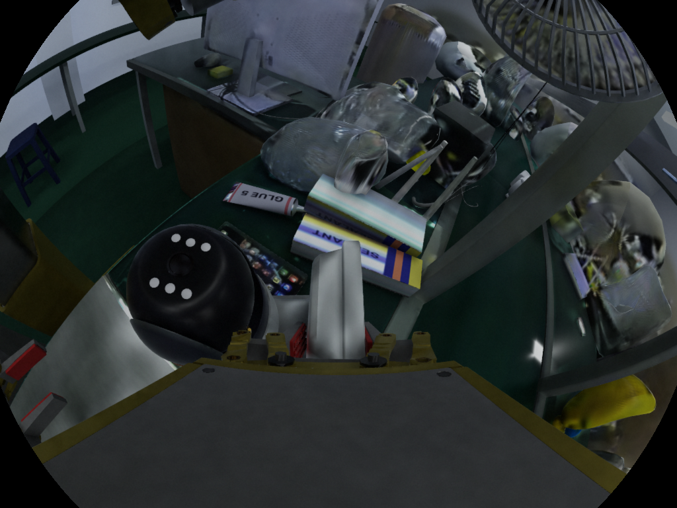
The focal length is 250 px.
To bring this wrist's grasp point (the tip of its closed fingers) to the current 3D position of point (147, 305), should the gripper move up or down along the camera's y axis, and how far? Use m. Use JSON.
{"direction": "up", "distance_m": 0.035}

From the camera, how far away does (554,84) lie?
0.084 metres

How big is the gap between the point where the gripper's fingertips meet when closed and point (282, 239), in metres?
0.253

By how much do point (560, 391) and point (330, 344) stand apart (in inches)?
24.00

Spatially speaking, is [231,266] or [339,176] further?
[339,176]

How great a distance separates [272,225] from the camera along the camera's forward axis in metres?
0.419

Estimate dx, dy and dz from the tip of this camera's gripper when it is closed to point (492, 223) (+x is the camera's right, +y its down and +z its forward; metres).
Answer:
(0.197, -0.104, 0.078)

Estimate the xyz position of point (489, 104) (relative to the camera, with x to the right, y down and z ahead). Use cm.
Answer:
(96.1, -94.8, 119.0)

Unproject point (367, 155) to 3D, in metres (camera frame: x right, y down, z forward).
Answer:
(0.042, -0.145, 0.346)

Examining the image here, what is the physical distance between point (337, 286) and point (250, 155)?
69.7 cm

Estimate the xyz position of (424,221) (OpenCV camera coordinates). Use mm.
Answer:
(162, -62, 449)

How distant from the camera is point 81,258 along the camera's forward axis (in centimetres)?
83.8

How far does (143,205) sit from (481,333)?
162.4cm

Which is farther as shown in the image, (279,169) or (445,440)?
(279,169)

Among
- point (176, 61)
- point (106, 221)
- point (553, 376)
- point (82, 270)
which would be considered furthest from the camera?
point (106, 221)

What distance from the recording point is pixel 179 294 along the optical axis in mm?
123

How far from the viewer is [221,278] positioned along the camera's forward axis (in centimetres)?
14.0

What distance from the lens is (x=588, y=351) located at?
539 millimetres

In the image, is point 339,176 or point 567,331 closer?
point 339,176

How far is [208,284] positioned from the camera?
0.440 feet

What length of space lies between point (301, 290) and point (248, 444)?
13.66 inches

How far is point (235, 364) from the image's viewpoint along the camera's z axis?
7.2 cm

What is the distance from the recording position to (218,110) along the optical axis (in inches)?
22.97

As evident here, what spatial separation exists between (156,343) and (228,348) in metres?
0.068

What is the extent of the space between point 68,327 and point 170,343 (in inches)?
13.16

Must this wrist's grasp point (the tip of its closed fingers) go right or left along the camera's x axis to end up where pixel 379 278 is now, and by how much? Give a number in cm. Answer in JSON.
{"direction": "right", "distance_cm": 6.9}

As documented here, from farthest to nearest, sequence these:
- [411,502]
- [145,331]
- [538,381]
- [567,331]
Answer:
[567,331], [538,381], [145,331], [411,502]
